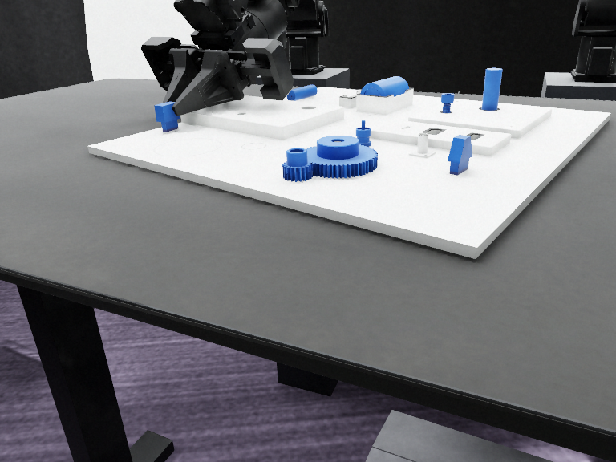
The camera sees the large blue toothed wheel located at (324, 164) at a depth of 37 cm.
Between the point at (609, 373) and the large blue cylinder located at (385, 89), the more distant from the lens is the large blue cylinder located at (385, 89).
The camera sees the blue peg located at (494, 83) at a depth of 51 cm.
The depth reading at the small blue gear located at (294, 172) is 37 cm.
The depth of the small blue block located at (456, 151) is 36 cm.
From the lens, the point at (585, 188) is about 36 cm away.
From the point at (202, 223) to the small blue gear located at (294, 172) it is 8 cm.
